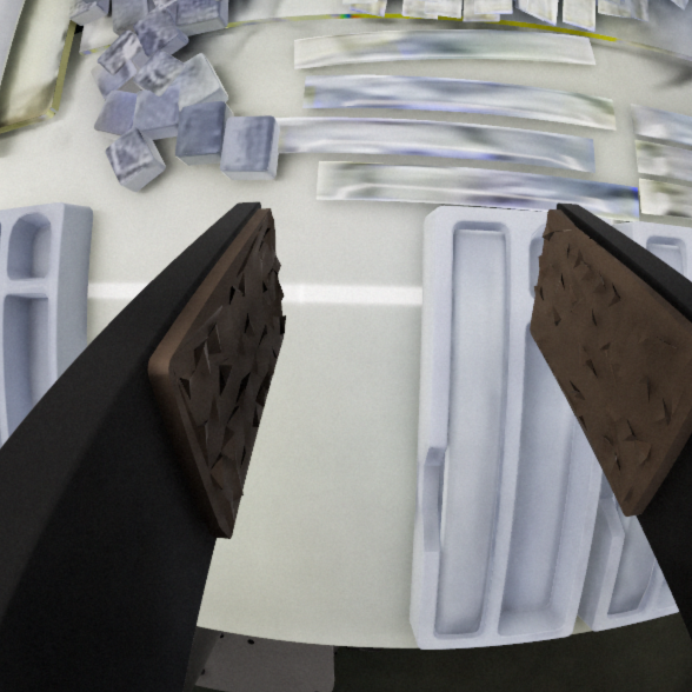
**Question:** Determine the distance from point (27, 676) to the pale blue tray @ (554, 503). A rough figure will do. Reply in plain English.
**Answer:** The 3D distance between point (27, 676) and the pale blue tray @ (554, 503) comes to 10 inches.

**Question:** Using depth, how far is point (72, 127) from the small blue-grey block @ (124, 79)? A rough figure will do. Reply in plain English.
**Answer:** Measured in 3D, the distance from point (72, 127) to the small blue-grey block @ (124, 79) is 2 inches.

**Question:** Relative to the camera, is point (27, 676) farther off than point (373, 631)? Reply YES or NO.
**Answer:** NO

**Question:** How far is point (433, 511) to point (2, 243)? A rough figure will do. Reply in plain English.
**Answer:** Going straight from point (433, 511) to point (2, 243) covers 12 inches.

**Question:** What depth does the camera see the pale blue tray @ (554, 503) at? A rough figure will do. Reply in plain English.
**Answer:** From the lens, the pale blue tray @ (554, 503) is about 9 inches away.

